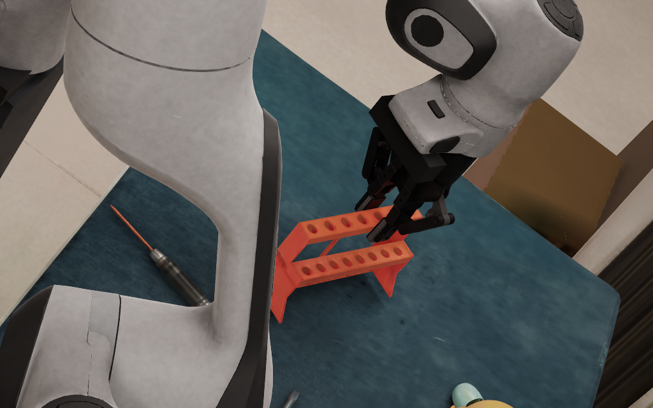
I'm trying to figure out if the surface at <458, 28> or the surface at <361, 222> is closer to the camera. Which?
The surface at <458, 28>.
Can you estimate how far the surface at <572, 18> is from the orange holder seen at <301, 273>?
About 0.38 metres.
Using depth, how far is the surface at <531, 180> from the surface at <564, 266>?
About 0.83 metres.
Could you tell me how far apart the surface at <251, 58> and the surface at <458, 28> really are?
About 0.54 metres.
Say which is more distant from the camera: the surface at <349, 153> or the orange holder seen at <301, 273>.
The surface at <349, 153>.
Which one is farther, camera-wise: the surface at <564, 266> or the surface at <251, 58>?
The surface at <564, 266>.
Work out how far the surface at <572, 18> is from the camera's viewpoint.
About 1.40 metres.
